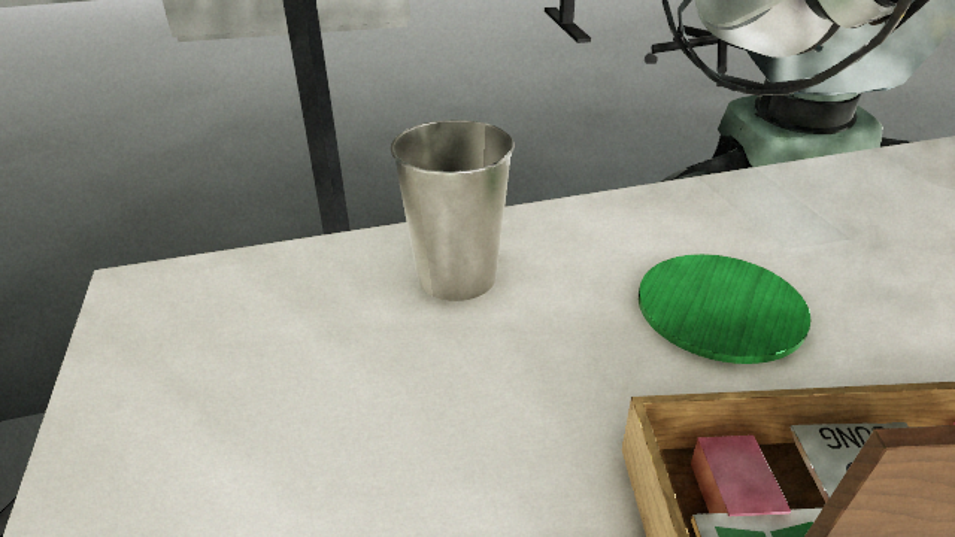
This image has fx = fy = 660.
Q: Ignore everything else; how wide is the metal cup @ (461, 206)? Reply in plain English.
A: My estimate is 5.0cm.
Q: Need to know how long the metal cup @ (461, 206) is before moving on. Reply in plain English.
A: I'd say 9.7cm.
